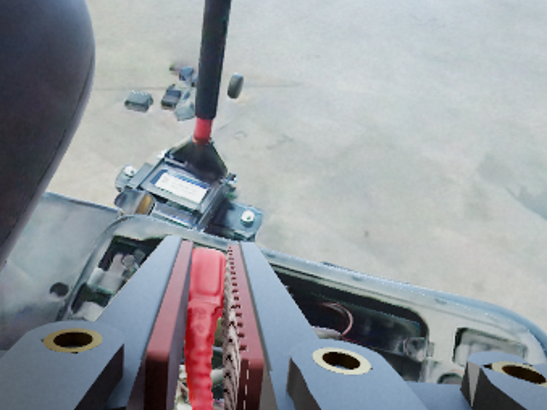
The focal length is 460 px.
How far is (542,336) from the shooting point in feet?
0.972

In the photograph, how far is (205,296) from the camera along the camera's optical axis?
0.388 ft

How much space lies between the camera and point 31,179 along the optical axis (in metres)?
0.178

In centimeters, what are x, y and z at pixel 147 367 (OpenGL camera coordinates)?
(-1.6, -2.1, -5.6)

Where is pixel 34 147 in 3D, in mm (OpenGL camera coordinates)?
(-95, 22, -174)

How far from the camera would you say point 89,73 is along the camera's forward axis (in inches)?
8.58

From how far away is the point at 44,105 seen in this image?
0.175m

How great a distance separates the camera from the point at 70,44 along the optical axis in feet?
0.624

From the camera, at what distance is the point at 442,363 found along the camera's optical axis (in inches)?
10.70

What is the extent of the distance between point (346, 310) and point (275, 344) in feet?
0.855

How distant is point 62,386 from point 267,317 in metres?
0.040

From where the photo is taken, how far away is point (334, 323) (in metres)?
0.319

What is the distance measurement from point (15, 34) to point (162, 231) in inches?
7.50

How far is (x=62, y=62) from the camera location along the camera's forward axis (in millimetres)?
184

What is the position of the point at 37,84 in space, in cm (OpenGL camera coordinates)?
(-9.0, 4.5, -16.9)
